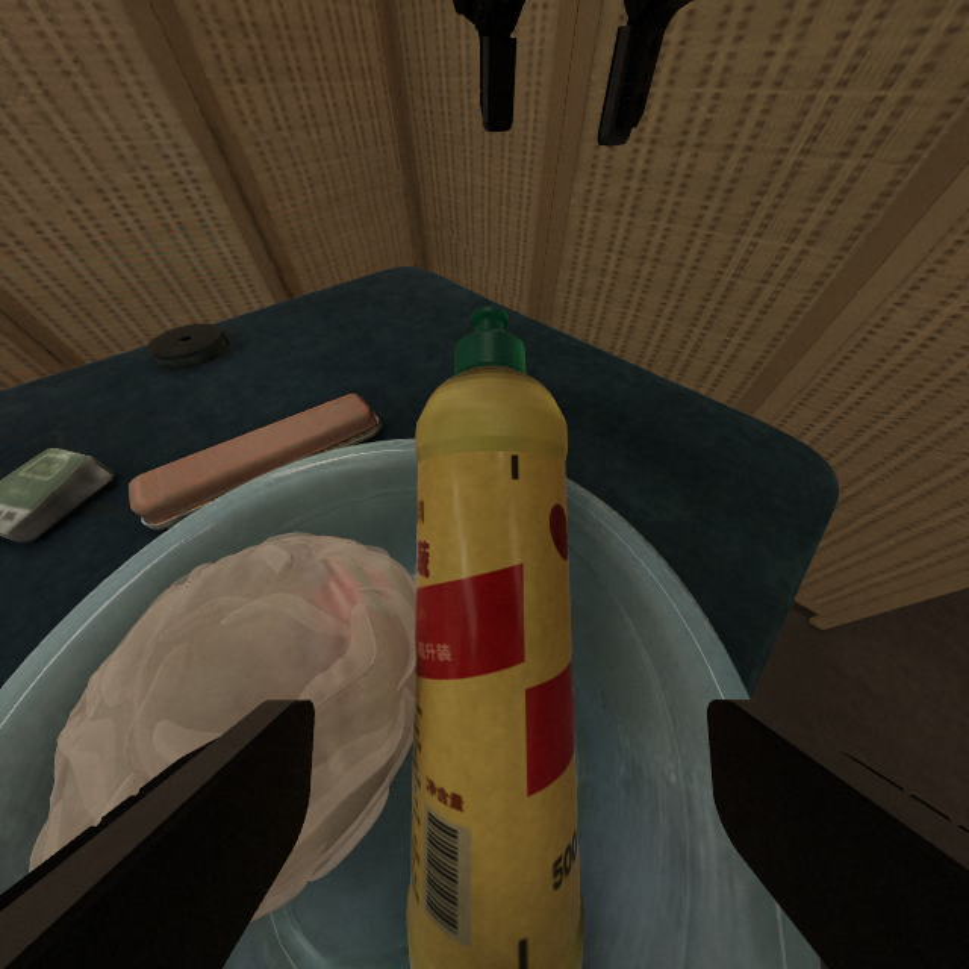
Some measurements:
Viewed through the wrist-mounted camera, the pink case at [203, 468] is displaced vertically from the gripper's boresight by 3.4 inches up.
To line the gripper up with the spot at [31, 462] in its own frame, it must move 3.6 inches up.
Relative to where the gripper currently aims, the spot at [412, 551] lies 2.2 inches left and 0.8 inches up.
With respect to the gripper tips, the lateral displacement of the pink case at [203, 468] is 9.2 inches left.
In the pointing direction, the distance still to close between the jaws and the yellow bottle at [521, 742] is 1.6 inches.
